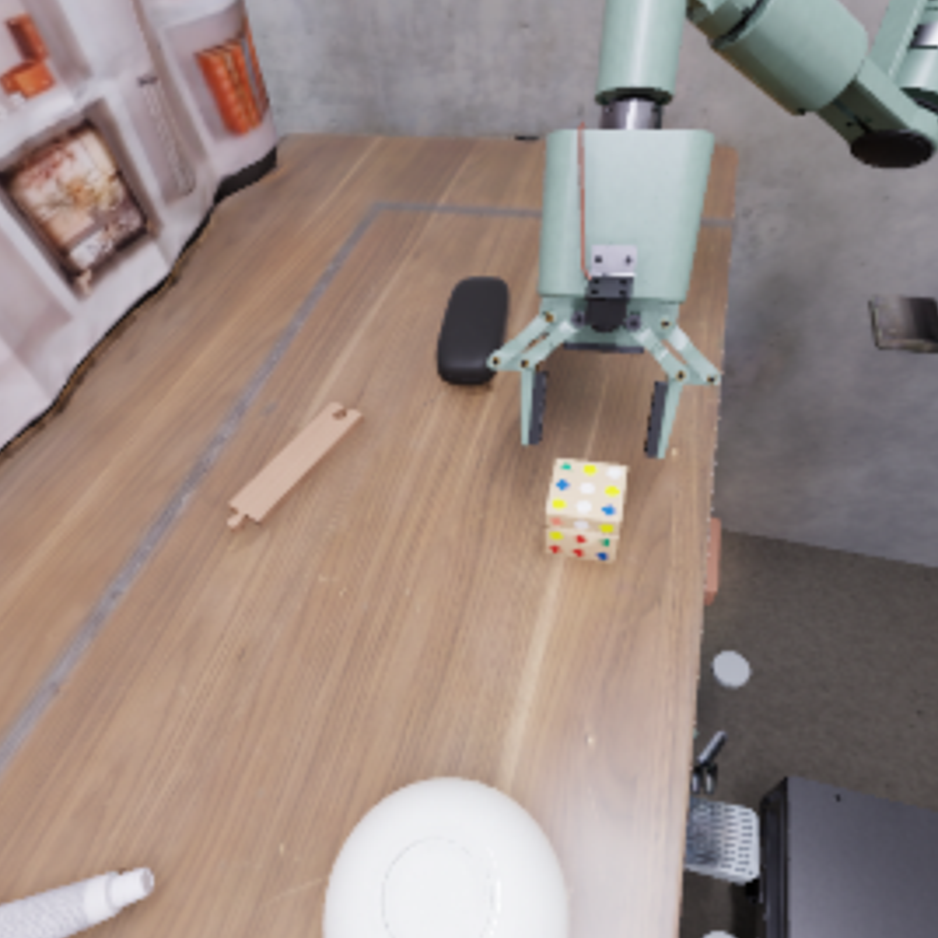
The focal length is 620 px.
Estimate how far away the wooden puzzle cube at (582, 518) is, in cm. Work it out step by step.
Actual span ≈ 7.4 cm
Opposite edges: (579, 556), (589, 462)
Apparent span = √((589 − 579)² + (556 − 462)²) = 95 px
Distance from the camera = focal length × actual span ÷ apparent span = 620 × 7.4 ÷ 95 = 48.3 cm
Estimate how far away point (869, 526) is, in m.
1.39
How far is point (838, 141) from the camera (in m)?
0.86
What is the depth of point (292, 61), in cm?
98.9
